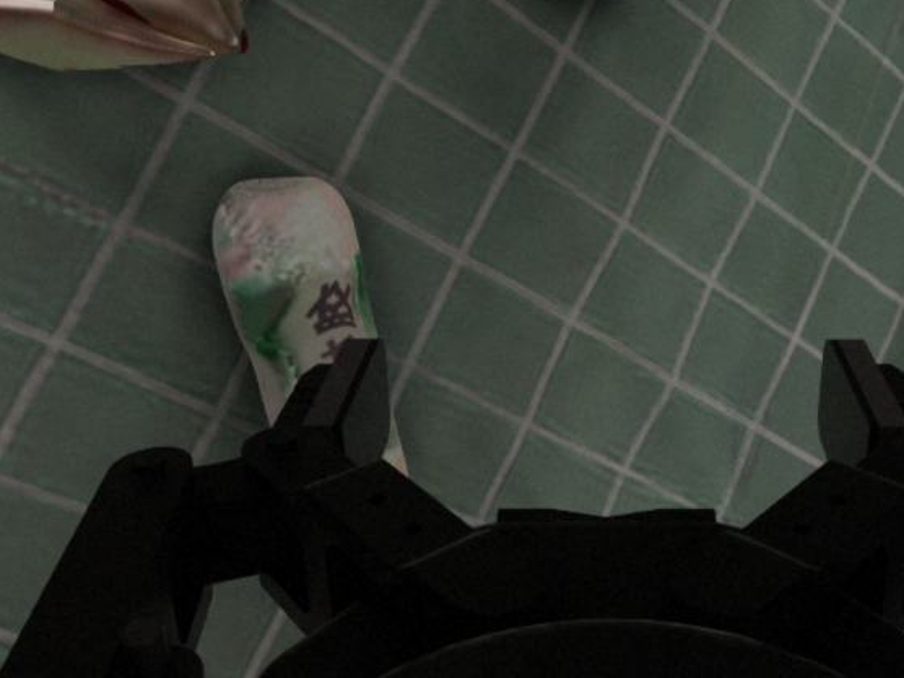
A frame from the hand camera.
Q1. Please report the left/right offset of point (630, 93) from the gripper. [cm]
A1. right by 1.0

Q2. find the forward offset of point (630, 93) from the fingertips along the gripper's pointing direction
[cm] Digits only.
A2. 17.7

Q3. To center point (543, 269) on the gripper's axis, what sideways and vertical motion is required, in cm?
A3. left by 1.9; down by 3.4

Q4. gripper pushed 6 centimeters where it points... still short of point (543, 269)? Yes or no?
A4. yes

